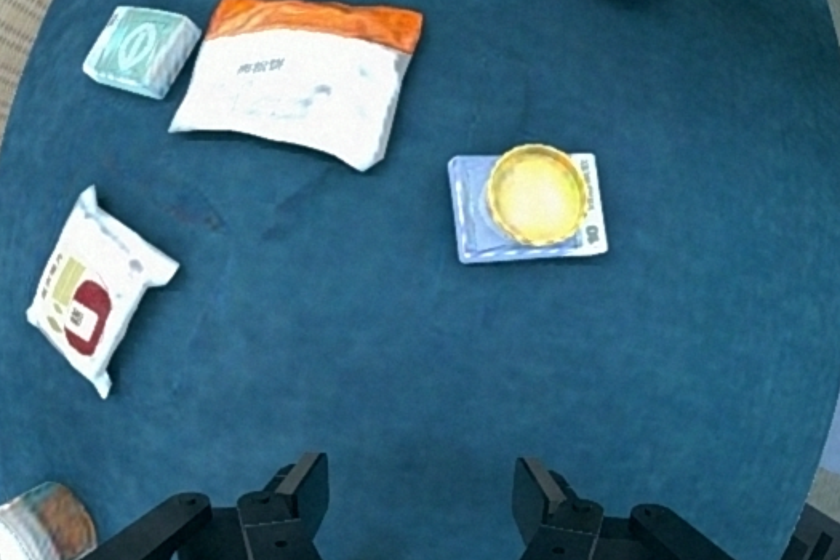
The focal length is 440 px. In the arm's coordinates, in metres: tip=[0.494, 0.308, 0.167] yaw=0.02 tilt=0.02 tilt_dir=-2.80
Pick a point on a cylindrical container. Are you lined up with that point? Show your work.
Cylindrical container: pixel (52, 509)
Going straight down, the gripper lands at: (425, 415)
Offset right in the image: about -0.261 m
Offset up in the image: about -0.085 m
Image right, in the arm's axes = (cos(yaw), sin(yaw)) = (cos(0.02), sin(0.02)) = (1.000, 0.020)
Image up, in the arm's axes = (-sin(yaw), cos(yaw)) = (-0.020, 1.000)
Move = offset right * image right + offset up * image up = -0.261 * (1.000, 0.020) + (-0.085) * (-0.020, 1.000) = (-0.259, -0.090) m
Goal = tip + move = (0.494, 0.308) + (-0.259, -0.090) = (0.235, 0.218) m
Distance to move = sqrt((-0.259)^2 + (-0.090)^2) = 0.274 m
Lined up (within 0.02 m)? 0.274 >= 0.02, so no
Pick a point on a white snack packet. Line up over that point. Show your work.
White snack packet: pixel (84, 272)
Going straight down, the gripper lands at: (425, 415)
Offset right in the image: about -0.197 m
Offset up in the image: about 0.078 m
Image right, in the arm's axes = (cos(yaw), sin(yaw)) = (cos(0.02), sin(0.02)) = (1.000, 0.020)
Image up, in the arm's axes = (-sin(yaw), cos(yaw)) = (-0.020, 1.000)
Move = offset right * image right + offset up * image up = -0.197 * (1.000, 0.020) + 0.078 * (-0.020, 1.000) = (-0.199, 0.074) m
Goal = tip + move = (0.494, 0.308) + (-0.199, 0.074) = (0.295, 0.382) m
Distance to move = sqrt((-0.199)^2 + 0.074^2) = 0.212 m
Lined up already (within 0.02 m)? 0.212 >= 0.02, so no
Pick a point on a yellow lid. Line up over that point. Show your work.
Yellow lid: pixel (554, 199)
Going straight down, the gripper lands at: (425, 415)
Offset right in the image: about 0.060 m
Offset up in the image: about 0.111 m
Image right, in the arm's axes = (cos(yaw), sin(yaw)) = (cos(0.02), sin(0.02)) = (1.000, 0.020)
Image up, in the arm's axes = (-sin(yaw), cos(yaw)) = (-0.020, 1.000)
Move = offset right * image right + offset up * image up = 0.060 * (1.000, 0.020) + 0.111 * (-0.020, 1.000) = (0.058, 0.112) m
Goal = tip + move = (0.494, 0.308) + (0.058, 0.112) = (0.552, 0.420) m
Distance to move = sqrt(0.058^2 + 0.112^2) = 0.126 m
Lined up already (within 0.02 m)? 0.126 >= 0.02, so no
